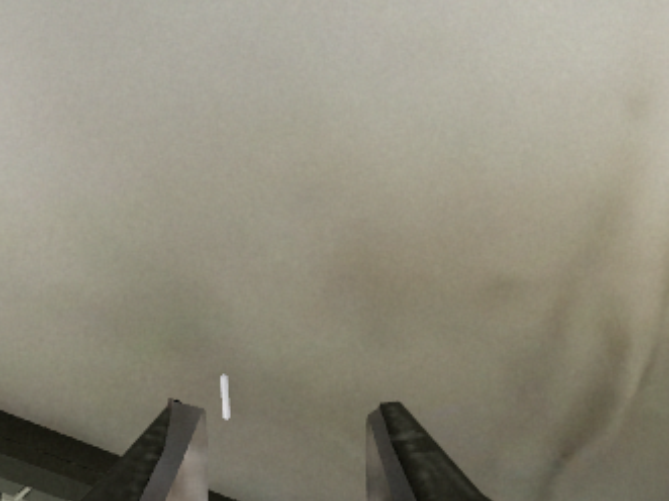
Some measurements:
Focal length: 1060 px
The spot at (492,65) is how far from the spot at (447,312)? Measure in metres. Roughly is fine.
0.04 metres.
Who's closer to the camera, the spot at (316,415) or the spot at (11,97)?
The spot at (11,97).
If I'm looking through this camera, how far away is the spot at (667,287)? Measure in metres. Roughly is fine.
0.16 metres.
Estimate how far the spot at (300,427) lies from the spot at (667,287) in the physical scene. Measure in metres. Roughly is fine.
0.06 metres.
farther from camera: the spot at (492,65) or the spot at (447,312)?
The spot at (447,312).
